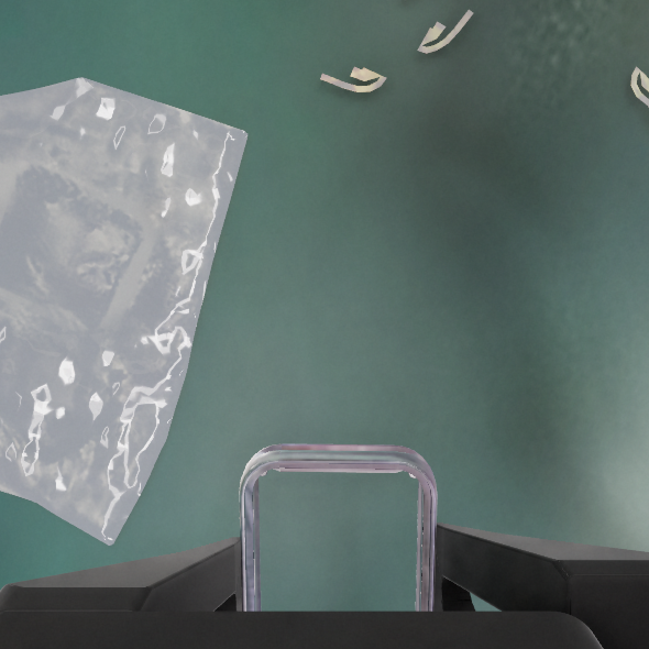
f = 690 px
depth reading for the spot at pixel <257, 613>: 3.0 inches.
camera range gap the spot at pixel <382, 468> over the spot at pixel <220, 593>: 0.8 inches.
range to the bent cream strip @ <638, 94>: 7.9 inches.
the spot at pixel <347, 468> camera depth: 5.7 inches.
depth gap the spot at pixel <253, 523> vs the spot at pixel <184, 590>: 2.2 inches.
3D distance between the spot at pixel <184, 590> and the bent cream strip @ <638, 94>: 7.3 inches.
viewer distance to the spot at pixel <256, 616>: 3.0 inches.
